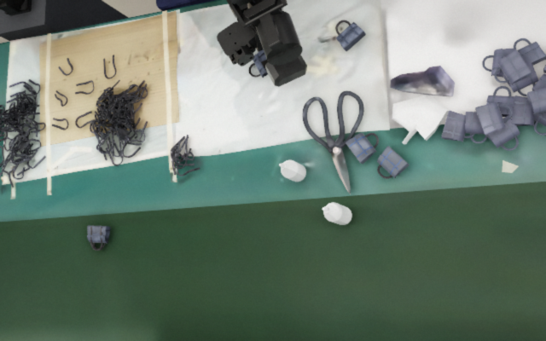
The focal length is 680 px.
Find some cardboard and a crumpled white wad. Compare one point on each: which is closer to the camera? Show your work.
Cardboard: at (129, 53), depth ≈ 138.1 cm
Crumpled white wad: at (414, 109), depth ≈ 111.3 cm
Compare the depths: 111.3 < 138.1
Closer: crumpled white wad
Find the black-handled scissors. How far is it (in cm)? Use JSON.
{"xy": [333, 145], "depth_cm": 116.1}
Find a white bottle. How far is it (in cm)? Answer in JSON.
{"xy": [337, 215], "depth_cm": 107.9}
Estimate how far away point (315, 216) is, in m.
1.165
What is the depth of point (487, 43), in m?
1.099
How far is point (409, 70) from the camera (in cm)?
114.2
